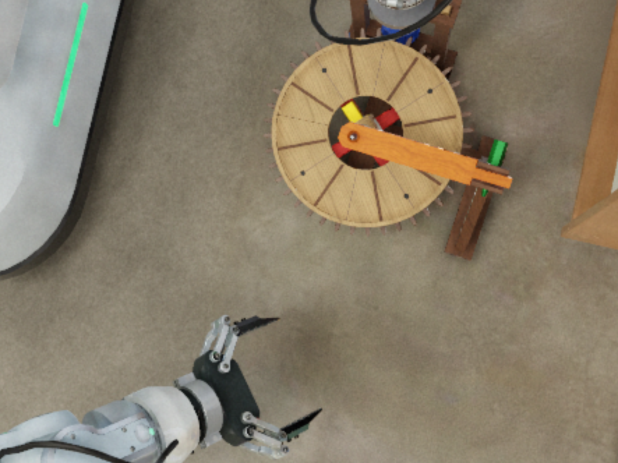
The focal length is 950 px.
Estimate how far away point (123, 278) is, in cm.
135.0
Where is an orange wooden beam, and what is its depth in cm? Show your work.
Pixel: (396, 144)
Edge pixels: (340, 132), (510, 182)
Apparent span = √((510 − 340)² + (182 − 132)²) = 177 px
Physical span ≈ 19.9 cm
Distance = focal length × physical span / apparent span = 950 × 19.9 / 177 = 106.8 cm
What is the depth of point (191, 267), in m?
1.335
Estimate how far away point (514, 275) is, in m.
1.255
